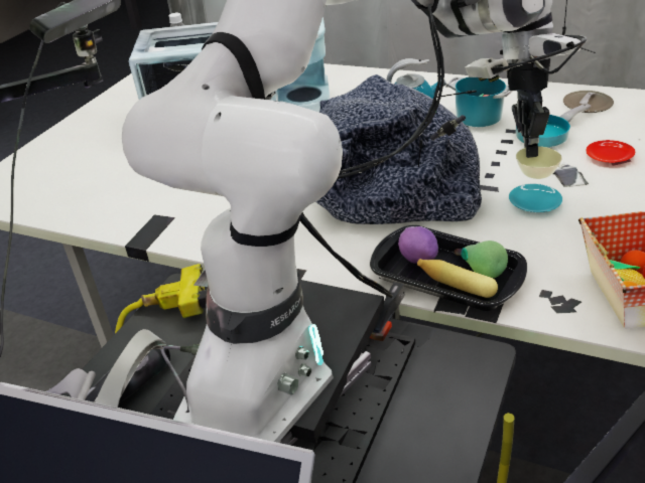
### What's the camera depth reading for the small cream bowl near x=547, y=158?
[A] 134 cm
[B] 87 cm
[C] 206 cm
A

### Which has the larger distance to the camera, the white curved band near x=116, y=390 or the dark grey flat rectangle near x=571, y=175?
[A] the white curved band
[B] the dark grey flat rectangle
B

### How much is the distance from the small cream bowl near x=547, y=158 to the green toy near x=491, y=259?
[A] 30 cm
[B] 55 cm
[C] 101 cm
A

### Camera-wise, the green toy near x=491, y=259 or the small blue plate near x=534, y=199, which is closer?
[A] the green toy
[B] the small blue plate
A

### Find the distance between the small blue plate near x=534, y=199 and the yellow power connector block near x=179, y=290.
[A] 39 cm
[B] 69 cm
B

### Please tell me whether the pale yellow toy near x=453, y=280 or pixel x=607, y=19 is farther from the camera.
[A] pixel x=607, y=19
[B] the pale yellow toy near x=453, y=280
A

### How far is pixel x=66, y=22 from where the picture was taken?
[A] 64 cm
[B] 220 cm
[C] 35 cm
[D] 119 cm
D

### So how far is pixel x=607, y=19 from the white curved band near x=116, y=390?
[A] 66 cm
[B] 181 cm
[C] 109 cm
B

